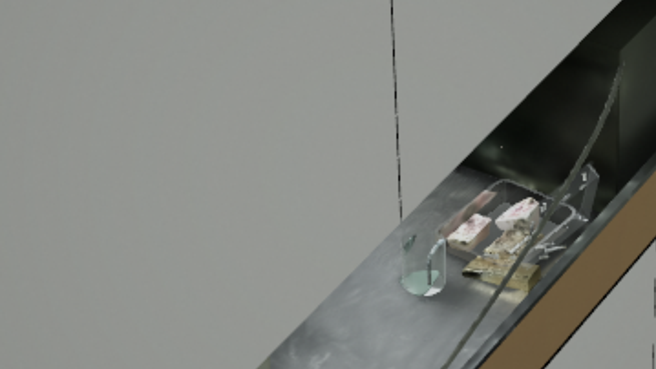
Measure how far the packet located at (479,223) and the clear glass container located at (424,265) are from each other. Use feet.

0.6 ft.

How far back from the lens is the point at (571,143) in feet?

14.0 ft.

What is the depth value of the clear glass container located at (424,265) in feet?

13.6 ft.

Check: the packet located at (479,223) nearer than 9.3 ft to camera?

No.

Looking at this photo, what's the depth of the point at (631,150) in feet?

13.9 ft.

